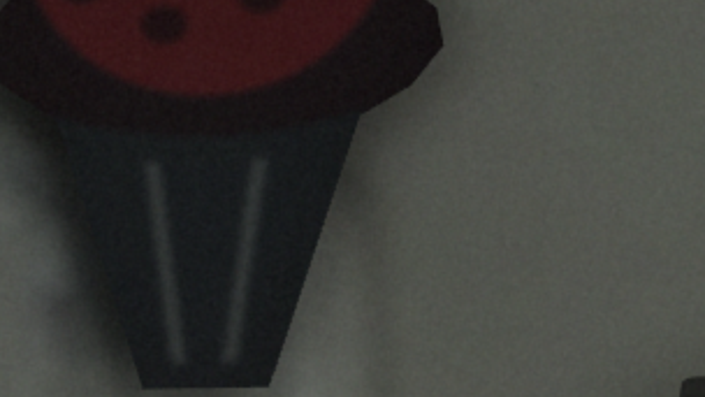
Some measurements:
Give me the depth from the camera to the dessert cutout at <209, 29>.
Around 9.6 centimetres.
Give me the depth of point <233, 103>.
Around 9.7 centimetres.
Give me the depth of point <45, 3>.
Around 9.5 centimetres.
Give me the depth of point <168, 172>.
Around 9.8 centimetres.
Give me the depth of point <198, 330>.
Around 10.2 centimetres.
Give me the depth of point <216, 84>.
Around 9.7 centimetres.
